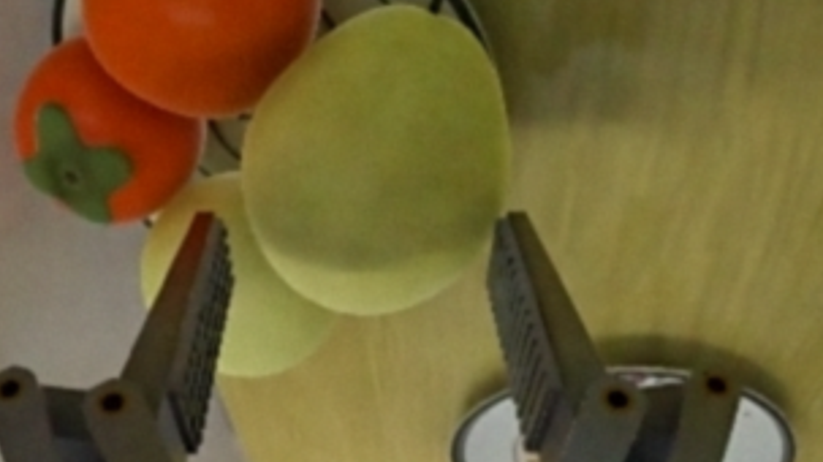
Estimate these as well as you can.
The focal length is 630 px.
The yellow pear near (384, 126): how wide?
7.4 cm

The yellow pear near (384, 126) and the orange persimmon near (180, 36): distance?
5.7 cm

